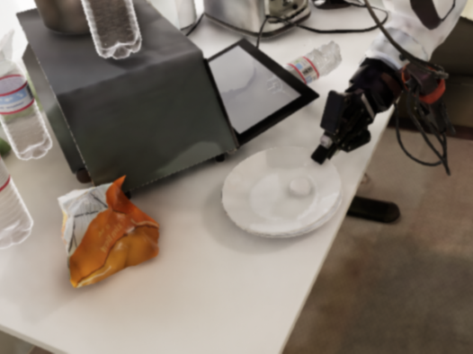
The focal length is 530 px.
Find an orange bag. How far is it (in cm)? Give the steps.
Pixel: (91, 234)
Endpoints: (63, 242), (150, 217)
Size in the image = √((150 − 63)² + (242 − 217)²) = 91 px
Physical size ≈ 11.8 cm
Distance = focal length × physical size / size in the image = 530 × 11.8 / 91 = 68.7 cm
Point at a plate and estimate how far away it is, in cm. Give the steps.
Pixel: (245, 195)
Endpoints: (222, 190), (340, 190)
Size in the image = 340 − 222 = 118 px
Physical size ≈ 16.9 cm
Distance = focal length × physical size / size in the image = 530 × 16.9 / 118 = 75.9 cm
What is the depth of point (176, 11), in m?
1.245
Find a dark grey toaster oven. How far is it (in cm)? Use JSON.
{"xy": [150, 91], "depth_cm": 72.4}
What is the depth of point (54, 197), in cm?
82.9
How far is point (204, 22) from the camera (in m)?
1.321
